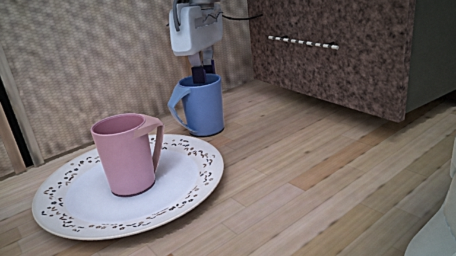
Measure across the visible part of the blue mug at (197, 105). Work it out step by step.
True span ≈ 10.0 cm
Edges: (168, 107), (223, 104)
Span in the image = √((223 - 168)² + (107 - 104)²) = 55 px
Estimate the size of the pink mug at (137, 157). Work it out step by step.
True span ≈ 11.8 cm
Edges: (122, 113), (148, 190)
Span in the image = √((148 - 122)² + (190 - 113)²) = 81 px
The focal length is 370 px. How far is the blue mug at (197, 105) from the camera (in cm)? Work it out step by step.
Depth = focal length · true span / span in the image = 370 · 10.0 / 55 = 67.3 cm
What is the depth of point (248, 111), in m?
0.775
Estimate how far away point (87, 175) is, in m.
0.580
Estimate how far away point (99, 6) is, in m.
0.653
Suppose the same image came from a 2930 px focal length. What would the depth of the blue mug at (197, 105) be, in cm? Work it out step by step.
Depth = focal length · true span / span in the image = 2930 · 10.0 / 55 = 532.7 cm
